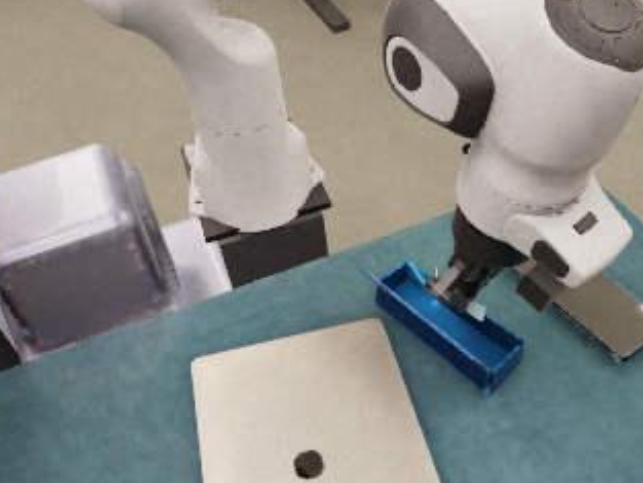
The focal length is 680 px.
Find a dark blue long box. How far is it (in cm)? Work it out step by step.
Position in the image: (487, 360)
Edge pixels: (390, 273), (511, 372)
Size in the image = √((511 − 390)² + (372 − 273)²) = 156 px
Actual size ≈ 17.0 cm
Distance from the camera = focal length × actual size ÷ size in the image = 680 × 17.0 ÷ 156 = 74.1 cm
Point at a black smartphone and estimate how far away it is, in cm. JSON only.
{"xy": [641, 325], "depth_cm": 69.4}
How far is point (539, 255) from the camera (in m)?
0.493
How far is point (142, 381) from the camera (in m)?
0.735
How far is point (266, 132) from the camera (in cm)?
78.9
